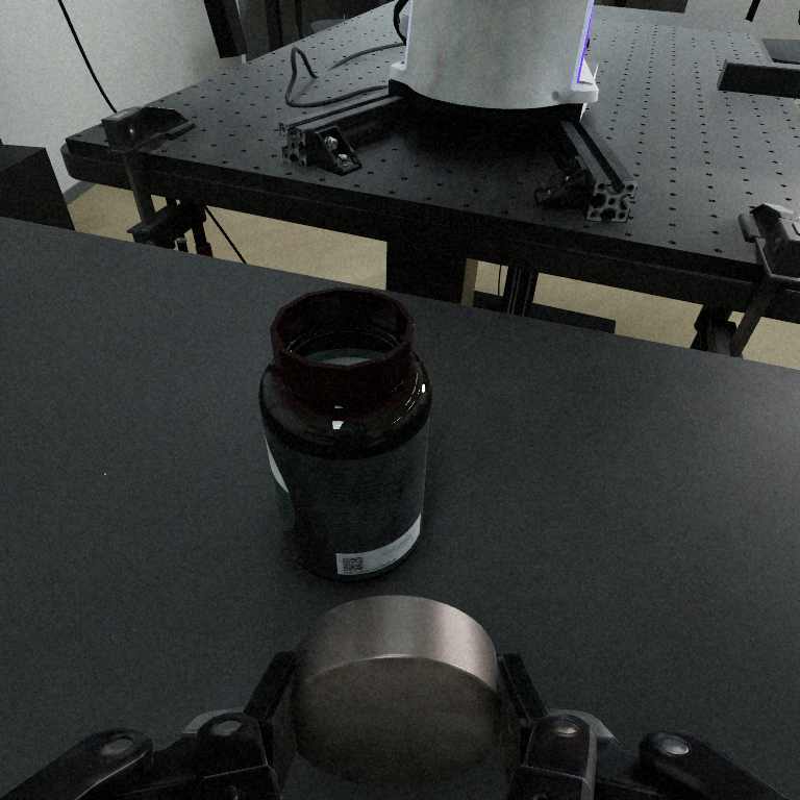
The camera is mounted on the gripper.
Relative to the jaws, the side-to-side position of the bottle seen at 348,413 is 1.6 centimetres to the left.
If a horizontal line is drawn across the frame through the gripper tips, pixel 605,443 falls above it.
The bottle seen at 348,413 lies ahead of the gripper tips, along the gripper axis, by 3.0 centimetres.
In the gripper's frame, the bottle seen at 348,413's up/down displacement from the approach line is 7.5 centimetres up.
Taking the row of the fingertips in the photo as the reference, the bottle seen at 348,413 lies above it.
